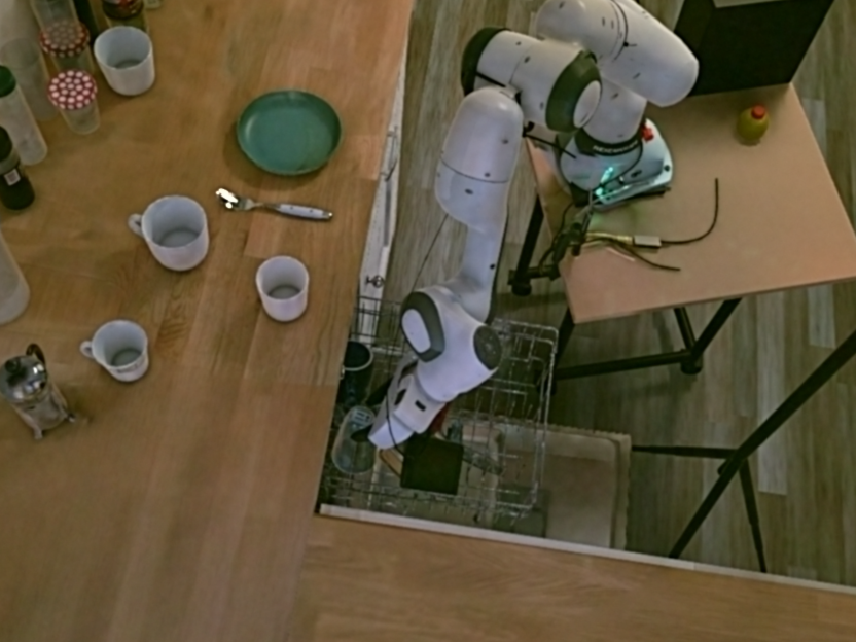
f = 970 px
### Set the gripper width for the white cup at (x=122, y=70): how wide is it?
Approximately 0.10 m

### Give me the depth of the green plate.
Approximately 1.79 m

### Hey, how wide's the wide white vessel?
Approximately 0.11 m

### Any idea how wide the green plate is?
Approximately 0.19 m

